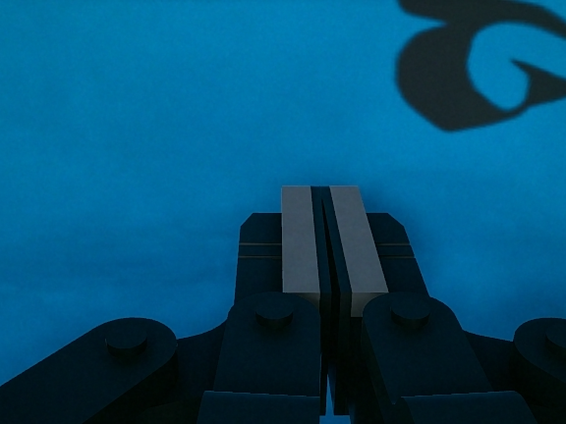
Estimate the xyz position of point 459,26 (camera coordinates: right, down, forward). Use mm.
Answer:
(35, -37, 159)

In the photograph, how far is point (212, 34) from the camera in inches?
6.17

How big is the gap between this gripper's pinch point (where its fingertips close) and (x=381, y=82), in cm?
4.3

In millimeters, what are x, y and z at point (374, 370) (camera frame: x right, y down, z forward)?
(11, 19, 95)

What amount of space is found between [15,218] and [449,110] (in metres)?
0.093

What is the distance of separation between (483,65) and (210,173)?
61 millimetres

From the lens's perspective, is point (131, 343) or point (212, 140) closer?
point (131, 343)

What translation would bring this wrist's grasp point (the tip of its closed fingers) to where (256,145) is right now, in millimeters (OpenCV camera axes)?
(-12, -21, 28)

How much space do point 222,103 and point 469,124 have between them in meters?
0.052

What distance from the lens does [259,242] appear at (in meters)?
0.129

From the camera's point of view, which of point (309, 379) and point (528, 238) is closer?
point (309, 379)

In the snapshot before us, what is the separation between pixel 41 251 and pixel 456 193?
91 millimetres

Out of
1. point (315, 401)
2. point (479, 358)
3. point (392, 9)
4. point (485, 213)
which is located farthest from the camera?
point (485, 213)

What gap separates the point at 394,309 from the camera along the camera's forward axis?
101mm

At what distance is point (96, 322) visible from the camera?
0.177 m

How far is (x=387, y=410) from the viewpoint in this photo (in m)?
0.089

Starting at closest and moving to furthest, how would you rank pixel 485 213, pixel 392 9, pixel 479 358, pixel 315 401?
1. pixel 315 401
2. pixel 479 358
3. pixel 392 9
4. pixel 485 213

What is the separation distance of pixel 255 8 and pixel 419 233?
0.063 meters

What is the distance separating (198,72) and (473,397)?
98mm

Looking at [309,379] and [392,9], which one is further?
[392,9]

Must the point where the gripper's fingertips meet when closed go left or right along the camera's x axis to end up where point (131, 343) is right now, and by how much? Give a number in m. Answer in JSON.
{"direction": "left", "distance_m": 0.025}

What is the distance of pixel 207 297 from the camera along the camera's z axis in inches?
7.19

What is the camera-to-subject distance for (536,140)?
0.169 metres

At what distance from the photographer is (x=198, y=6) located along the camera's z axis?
0.507ft

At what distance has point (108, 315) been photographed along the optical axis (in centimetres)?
17.7

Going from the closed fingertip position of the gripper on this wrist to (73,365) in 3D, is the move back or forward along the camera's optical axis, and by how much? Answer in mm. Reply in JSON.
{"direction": "back", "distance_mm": 48}

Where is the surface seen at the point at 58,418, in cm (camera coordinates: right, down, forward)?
(-2.4, 2.2, 8.4)
